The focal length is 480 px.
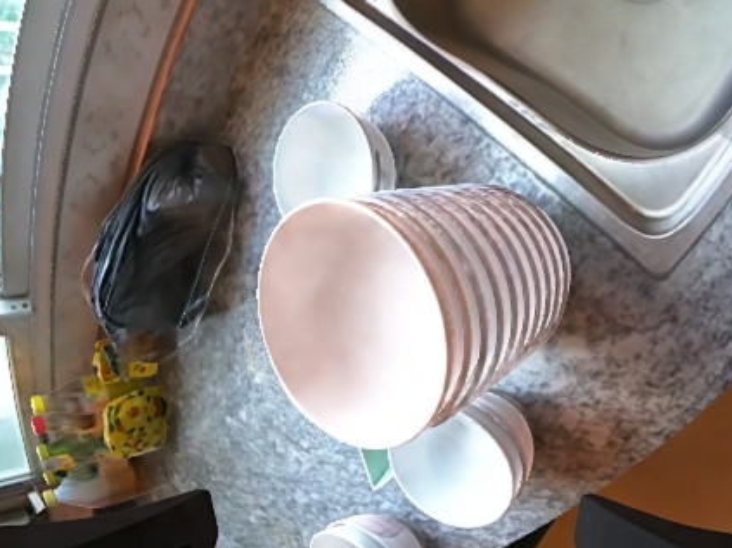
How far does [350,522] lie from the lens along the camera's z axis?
0.440 meters

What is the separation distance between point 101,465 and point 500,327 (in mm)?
966

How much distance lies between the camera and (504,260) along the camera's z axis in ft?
0.695

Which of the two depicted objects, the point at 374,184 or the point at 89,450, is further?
the point at 89,450

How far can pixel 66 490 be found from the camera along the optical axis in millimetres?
789

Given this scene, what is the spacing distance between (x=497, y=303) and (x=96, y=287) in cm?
51.3

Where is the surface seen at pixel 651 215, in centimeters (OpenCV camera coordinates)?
(19.9, -3.5, 29.5)

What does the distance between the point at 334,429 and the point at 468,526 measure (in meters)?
0.167

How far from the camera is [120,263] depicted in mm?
515

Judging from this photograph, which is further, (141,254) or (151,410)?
(151,410)

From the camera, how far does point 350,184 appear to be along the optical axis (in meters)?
0.432

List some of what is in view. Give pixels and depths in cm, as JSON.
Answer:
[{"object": "yellow spotted package", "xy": [130, 417], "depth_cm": 75.6}, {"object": "steel double sink", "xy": [670, 180], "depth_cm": 28.1}, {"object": "white bowl", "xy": [364, 275], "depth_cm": 26.1}, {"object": "black plastic bag", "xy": [123, 286], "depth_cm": 51.3}]

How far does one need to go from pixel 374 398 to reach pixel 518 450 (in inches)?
4.87

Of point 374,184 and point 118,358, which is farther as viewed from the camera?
point 118,358

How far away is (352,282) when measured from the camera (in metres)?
0.265

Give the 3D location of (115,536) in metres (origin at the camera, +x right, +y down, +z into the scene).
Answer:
(-0.041, 0.045, 0.065)

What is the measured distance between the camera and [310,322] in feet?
0.874

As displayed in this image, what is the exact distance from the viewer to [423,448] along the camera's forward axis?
37.6cm
